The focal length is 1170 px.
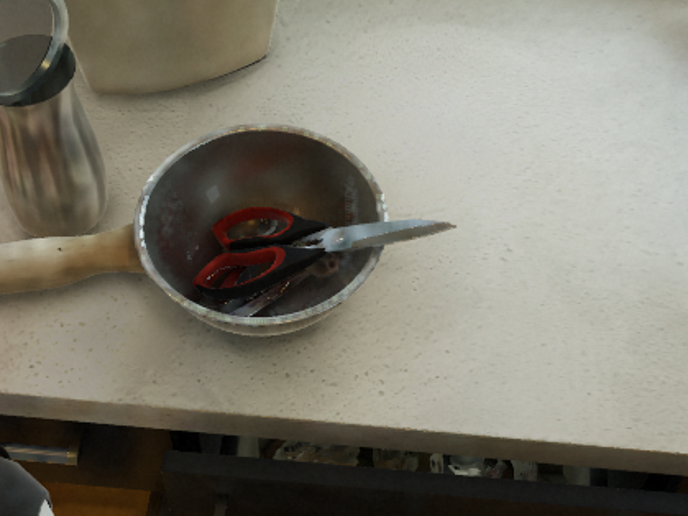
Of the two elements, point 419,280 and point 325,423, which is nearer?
point 325,423

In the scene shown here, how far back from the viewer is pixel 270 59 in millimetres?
1133

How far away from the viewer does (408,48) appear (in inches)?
45.11

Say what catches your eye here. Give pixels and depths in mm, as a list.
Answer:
- red handled utensil (350, 240): 908 mm
- strainer (15, 28): 905 mm
- wooden rolling pin (4, 271): 932 mm

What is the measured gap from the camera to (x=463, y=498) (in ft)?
2.980

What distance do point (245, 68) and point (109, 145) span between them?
0.513ft

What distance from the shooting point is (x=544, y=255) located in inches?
39.19

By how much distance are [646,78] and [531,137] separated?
0.142 metres

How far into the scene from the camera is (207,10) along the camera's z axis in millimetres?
1028

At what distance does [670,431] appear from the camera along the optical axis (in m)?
0.896

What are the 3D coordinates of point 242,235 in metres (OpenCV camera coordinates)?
(-0.087, -0.019, 0.998)

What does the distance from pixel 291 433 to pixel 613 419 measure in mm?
249

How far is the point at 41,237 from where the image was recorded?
0.990 meters

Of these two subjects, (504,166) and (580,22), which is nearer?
(504,166)

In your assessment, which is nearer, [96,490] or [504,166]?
[504,166]

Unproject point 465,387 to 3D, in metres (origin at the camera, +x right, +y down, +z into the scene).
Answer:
(0.095, 0.101, 0.916)

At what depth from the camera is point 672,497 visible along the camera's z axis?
909 millimetres

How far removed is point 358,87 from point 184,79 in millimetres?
164
